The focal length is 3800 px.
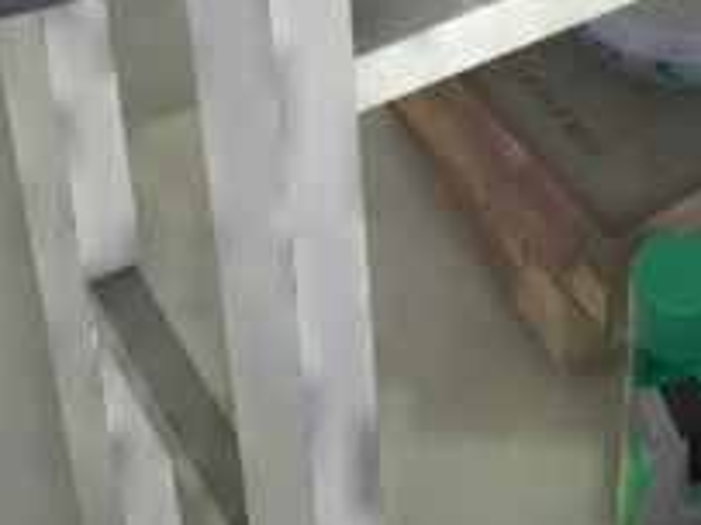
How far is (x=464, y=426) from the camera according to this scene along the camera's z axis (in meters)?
0.94

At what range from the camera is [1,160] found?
1.09 metres

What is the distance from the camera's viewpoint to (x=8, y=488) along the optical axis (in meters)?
1.22

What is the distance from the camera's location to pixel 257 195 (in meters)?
0.76

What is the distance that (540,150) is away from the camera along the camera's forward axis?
0.90m

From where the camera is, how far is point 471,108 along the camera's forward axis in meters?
0.92

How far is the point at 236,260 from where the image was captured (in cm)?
80.0

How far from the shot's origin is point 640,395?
810 millimetres

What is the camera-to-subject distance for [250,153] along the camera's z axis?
751 millimetres
